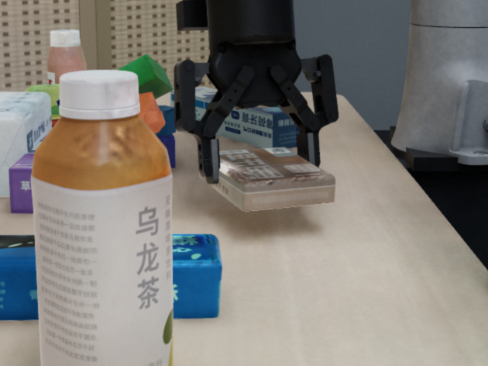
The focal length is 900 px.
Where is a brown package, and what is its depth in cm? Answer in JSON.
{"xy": [289, 182], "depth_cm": 71.0}
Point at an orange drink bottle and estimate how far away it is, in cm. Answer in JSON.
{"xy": [125, 254], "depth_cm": 42.4}
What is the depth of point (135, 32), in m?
1.828
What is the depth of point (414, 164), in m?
0.956
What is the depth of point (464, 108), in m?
0.954
